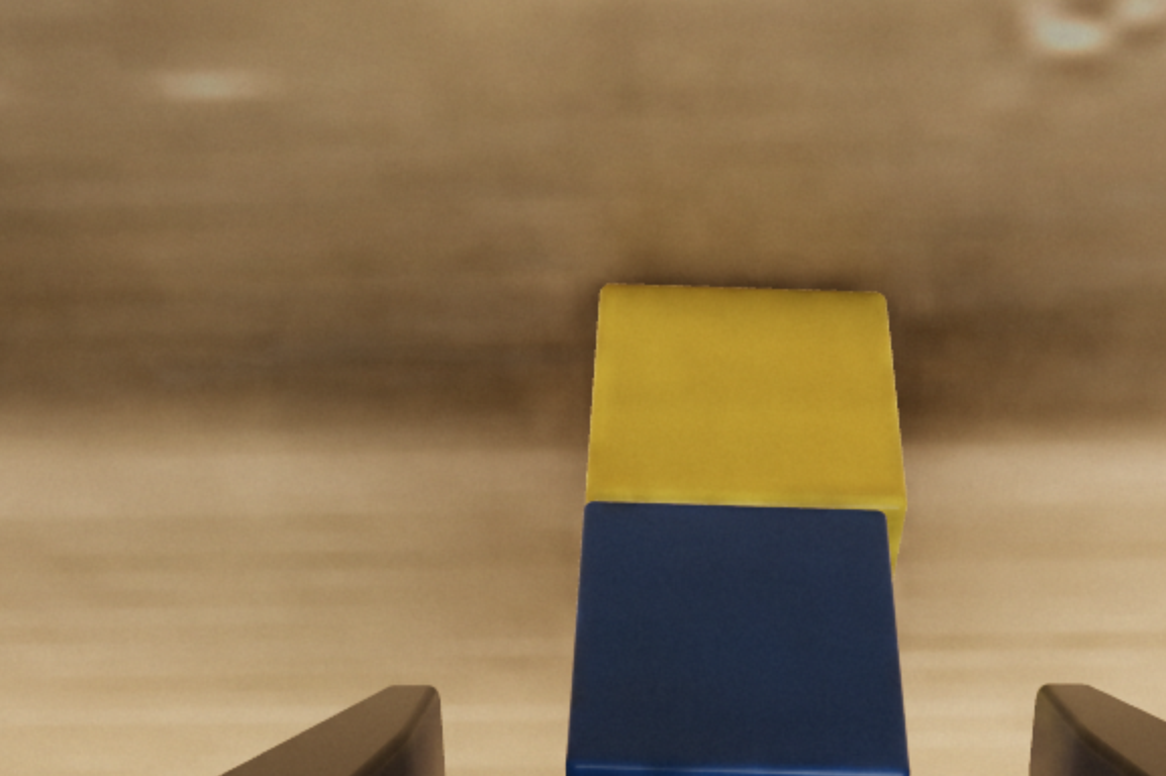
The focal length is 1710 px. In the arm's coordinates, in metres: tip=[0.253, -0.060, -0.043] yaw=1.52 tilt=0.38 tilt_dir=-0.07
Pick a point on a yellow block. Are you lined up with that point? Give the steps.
Yellow block: pixel (665, 429)
Going straight down, the gripper lands at: (736, 581)
Error right in the picture ≈ -0.007 m
Error up in the picture ≈ 0.012 m
Picture right, in the arm's axes = (cos(yaw), sin(yaw)) = (cos(1.52), sin(1.52)) = (0.051, 0.999)
Picture up, in the arm's axes = (-sin(yaw), cos(yaw)) = (-0.999, 0.051)
Move = error right · picture right + error up · picture up = -0.007 · (0.051, 0.999) + 0.012 · (-0.999, 0.051) = (-0.012, -0.006) m
Goal = tip + move = (0.253, -0.060) + (-0.012, -0.006) = (0.241, -0.066) m
Distance to move = √((-0.012)² + (-0.006)²) = 0.013 m
Lined up (within 0.02 m)? 0.013 < 0.02, so yes
